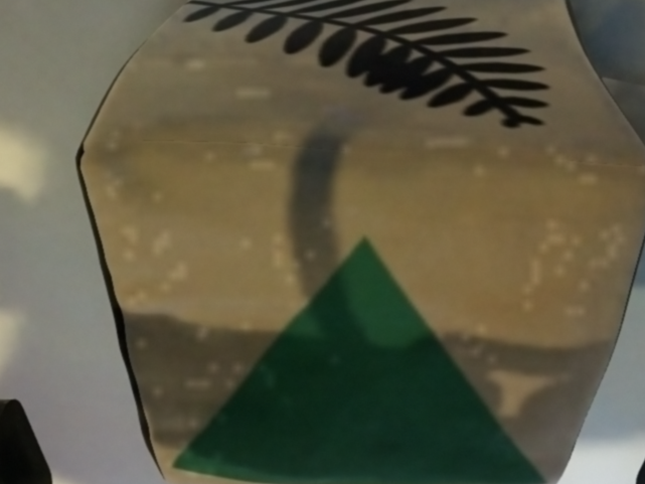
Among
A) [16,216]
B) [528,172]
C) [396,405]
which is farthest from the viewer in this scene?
[16,216]

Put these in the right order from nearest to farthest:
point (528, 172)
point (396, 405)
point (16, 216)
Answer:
point (528, 172) → point (396, 405) → point (16, 216)

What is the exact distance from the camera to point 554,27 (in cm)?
12.5

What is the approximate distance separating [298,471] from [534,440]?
41mm

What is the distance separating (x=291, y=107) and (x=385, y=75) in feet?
0.058

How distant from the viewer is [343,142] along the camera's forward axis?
90 millimetres

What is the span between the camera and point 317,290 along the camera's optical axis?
0.099 m

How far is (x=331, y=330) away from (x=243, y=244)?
0.064 ft

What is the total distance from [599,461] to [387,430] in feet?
0.561

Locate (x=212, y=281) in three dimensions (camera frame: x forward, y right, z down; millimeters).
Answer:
(99, -16, 6)

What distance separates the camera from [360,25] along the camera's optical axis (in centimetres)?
12.1

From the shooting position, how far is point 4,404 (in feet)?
0.292

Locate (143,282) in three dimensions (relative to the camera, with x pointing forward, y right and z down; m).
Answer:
(0.101, -0.026, 0.006)

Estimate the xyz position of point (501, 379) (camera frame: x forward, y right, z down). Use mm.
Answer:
(105, 27, 21)

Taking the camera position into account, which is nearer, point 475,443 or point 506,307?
point 506,307

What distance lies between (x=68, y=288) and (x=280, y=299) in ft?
0.405

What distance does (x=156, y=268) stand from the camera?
0.322 ft

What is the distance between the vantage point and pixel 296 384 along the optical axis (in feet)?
0.360

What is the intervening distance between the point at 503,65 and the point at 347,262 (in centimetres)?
4.2

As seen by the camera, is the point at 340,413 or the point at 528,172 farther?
the point at 340,413

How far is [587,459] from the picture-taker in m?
0.251

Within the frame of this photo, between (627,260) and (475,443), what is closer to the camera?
(627,260)

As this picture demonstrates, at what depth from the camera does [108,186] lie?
9.1 cm
